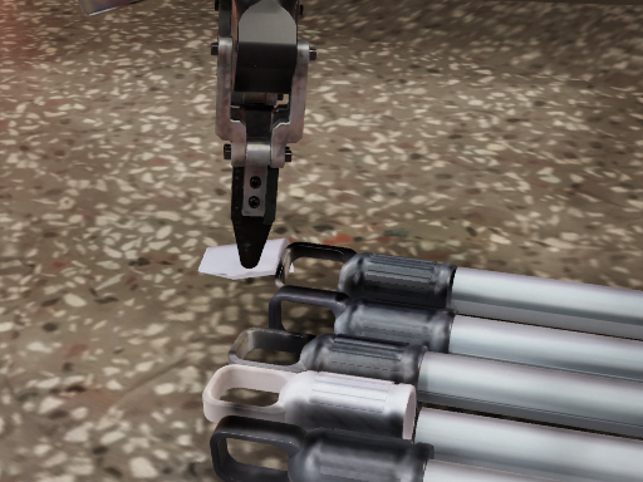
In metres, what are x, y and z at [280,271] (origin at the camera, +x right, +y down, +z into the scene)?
(-0.019, 0.014, 0.479)

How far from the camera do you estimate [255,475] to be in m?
0.39

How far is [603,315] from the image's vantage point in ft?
1.43

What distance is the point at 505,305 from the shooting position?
447 millimetres

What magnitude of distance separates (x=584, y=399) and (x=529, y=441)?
31 mm

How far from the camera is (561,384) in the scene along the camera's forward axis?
0.40 m

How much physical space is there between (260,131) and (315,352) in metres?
0.13

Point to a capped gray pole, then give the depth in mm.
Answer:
(382,279), 457 mm

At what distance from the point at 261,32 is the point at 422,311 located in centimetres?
13.4

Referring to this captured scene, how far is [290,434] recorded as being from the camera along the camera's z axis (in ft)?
1.23

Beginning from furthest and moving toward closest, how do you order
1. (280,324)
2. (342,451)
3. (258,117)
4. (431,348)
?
(258,117) > (280,324) > (431,348) > (342,451)

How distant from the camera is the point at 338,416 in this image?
0.39m

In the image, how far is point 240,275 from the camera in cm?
50.4

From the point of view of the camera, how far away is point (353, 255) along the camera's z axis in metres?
0.48

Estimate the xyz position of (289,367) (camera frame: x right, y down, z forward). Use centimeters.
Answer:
(-1.3, 5.2, 42.1)

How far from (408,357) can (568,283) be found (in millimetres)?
85

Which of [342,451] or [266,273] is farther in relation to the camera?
[266,273]
